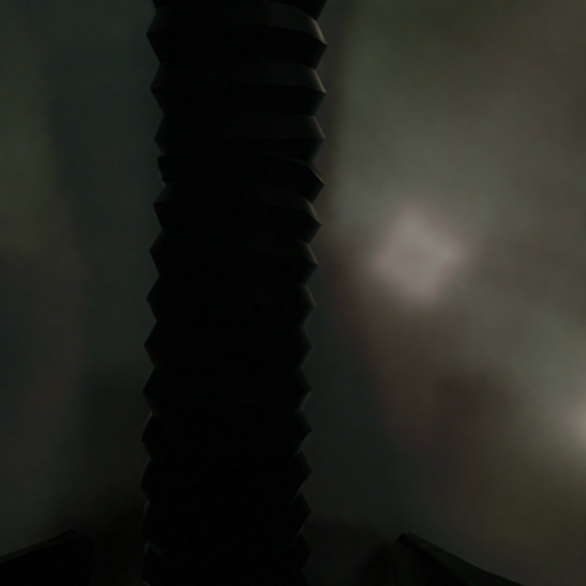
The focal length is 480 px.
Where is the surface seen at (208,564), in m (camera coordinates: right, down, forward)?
(-0.015, 0.050, 0.088)

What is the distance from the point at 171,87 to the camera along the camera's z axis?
0.288ft

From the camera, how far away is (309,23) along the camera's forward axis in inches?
3.57

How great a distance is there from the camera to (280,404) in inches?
3.57

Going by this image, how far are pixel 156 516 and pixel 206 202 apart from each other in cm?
6.2

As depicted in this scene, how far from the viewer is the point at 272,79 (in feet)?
0.282

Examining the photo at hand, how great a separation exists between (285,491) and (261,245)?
4.7 centimetres

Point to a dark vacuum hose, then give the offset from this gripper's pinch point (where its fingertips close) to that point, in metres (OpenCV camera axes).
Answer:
[213, 287], offset (0.000, -0.061, -0.035)

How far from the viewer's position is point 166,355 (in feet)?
0.295

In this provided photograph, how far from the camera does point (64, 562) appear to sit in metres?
0.111

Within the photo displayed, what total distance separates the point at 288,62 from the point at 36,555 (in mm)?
111

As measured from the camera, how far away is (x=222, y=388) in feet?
0.287

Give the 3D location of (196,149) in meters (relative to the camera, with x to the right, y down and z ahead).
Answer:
(-0.018, -0.026, 0.088)

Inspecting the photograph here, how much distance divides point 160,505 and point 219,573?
17 mm

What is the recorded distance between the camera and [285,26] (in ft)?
0.277
